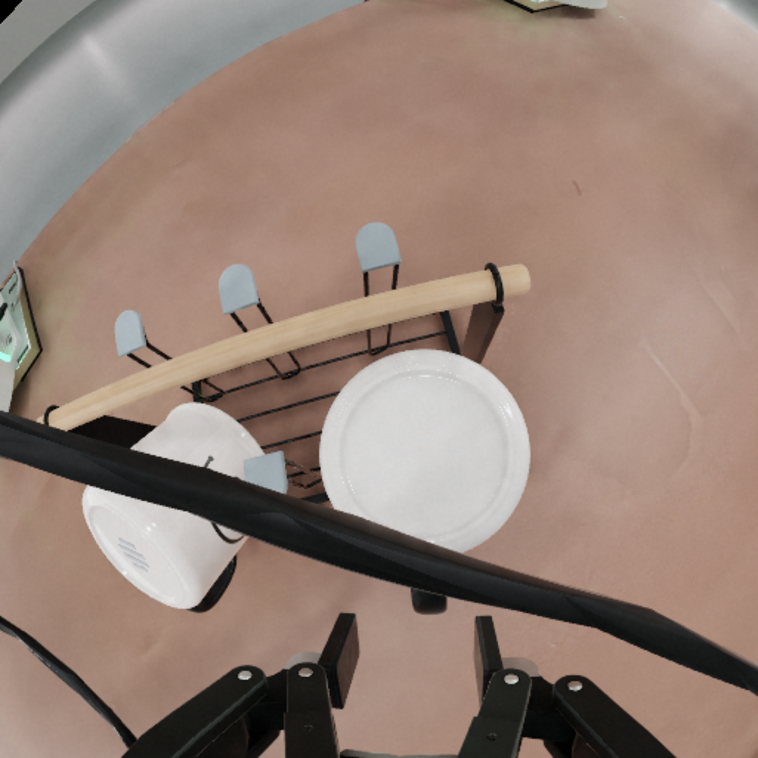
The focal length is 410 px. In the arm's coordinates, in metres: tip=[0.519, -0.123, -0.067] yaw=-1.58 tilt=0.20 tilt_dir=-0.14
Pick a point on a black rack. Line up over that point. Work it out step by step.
Black rack: at (241, 284)
Going straight down, the gripper lands at: (417, 612)
Offset right in the picture ≈ -0.086 m
Offset up in the picture ≈ 0.155 m
Picture right, in the arm's axes = (cos(yaw), sin(yaw)) = (cos(-1.58), sin(-1.58)) = (-0.009, -1.000)
Picture up, in the arm's axes = (-sin(yaw), cos(yaw)) = (1.000, -0.009)
Move = offset right · picture right + offset up · picture up = -0.086 · (-0.009, -1.000) + 0.155 · (1.000, -0.009) = (0.156, 0.085) m
New position = tip + move = (0.519, -0.123) + (0.156, 0.085) = (0.675, -0.038) m
Length of the move = √(0.156² + 0.085²) = 0.178 m
Lined up before the move (within 0.02 m)? 0.178 ≥ 0.02, so no
